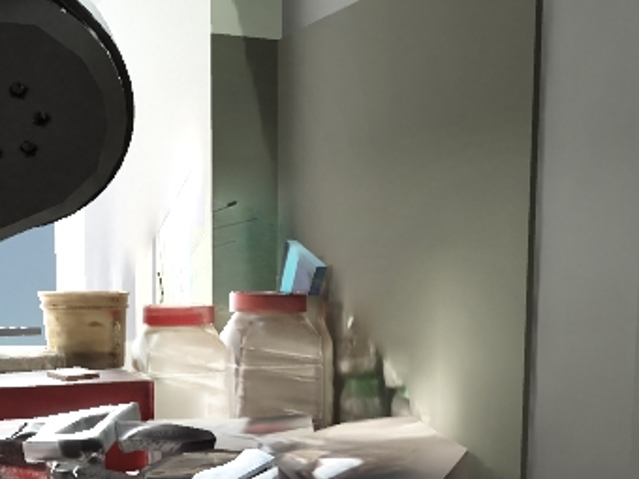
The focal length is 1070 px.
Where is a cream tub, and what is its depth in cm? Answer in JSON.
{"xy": [89, 320], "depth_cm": 146.5}
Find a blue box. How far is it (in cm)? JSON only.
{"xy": [305, 263], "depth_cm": 156.5}
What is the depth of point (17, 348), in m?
1.483
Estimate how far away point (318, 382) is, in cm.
153.3
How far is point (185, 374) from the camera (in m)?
1.485
